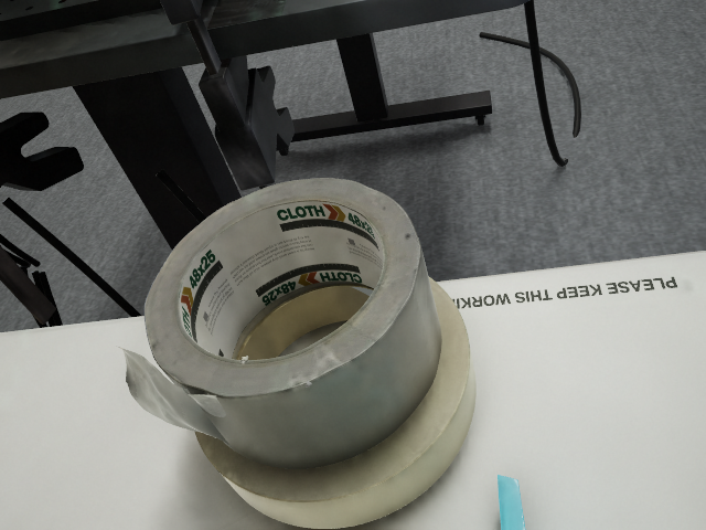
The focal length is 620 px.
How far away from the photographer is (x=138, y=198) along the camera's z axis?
1767mm

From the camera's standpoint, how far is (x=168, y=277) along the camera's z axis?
0.763 feet

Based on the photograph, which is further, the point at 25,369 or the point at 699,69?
the point at 699,69

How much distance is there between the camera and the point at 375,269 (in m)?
0.255

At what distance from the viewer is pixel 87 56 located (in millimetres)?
373

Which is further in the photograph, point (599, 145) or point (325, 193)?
point (599, 145)

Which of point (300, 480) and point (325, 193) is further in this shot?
point (325, 193)

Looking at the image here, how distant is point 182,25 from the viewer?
0.366 m

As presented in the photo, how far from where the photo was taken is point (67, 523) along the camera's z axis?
25.6cm

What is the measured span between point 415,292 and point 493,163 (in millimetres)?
1352

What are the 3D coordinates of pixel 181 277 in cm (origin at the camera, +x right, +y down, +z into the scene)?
(-6.4, 0.5, 23.0)

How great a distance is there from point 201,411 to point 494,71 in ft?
5.684

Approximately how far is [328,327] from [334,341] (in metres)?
0.103

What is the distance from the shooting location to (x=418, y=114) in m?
1.558

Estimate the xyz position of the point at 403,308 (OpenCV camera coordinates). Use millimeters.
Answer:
(16, 14, 195)

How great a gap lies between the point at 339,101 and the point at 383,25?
1.562 metres

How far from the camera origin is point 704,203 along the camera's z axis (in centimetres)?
124.8
